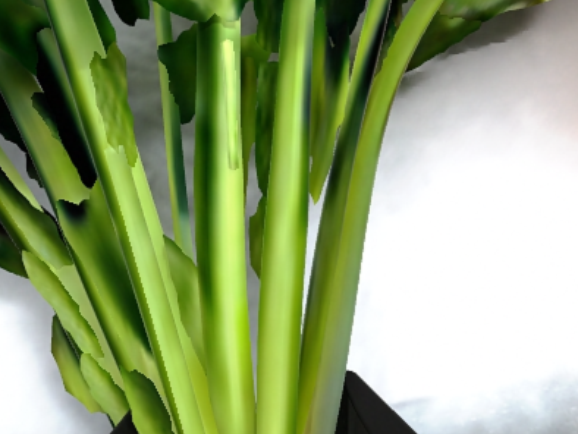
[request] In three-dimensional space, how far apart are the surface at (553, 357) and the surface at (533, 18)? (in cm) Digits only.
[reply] 9.1
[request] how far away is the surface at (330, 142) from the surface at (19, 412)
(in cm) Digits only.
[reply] 9.3
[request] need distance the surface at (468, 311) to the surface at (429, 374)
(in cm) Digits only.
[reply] 1.8
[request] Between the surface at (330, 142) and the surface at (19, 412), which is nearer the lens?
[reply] surface at (330, 142)
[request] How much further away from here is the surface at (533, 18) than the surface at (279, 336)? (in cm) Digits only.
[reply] 8.6
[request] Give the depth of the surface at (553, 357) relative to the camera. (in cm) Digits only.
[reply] 14.7
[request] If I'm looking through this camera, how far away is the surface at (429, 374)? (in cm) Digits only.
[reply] 14.3
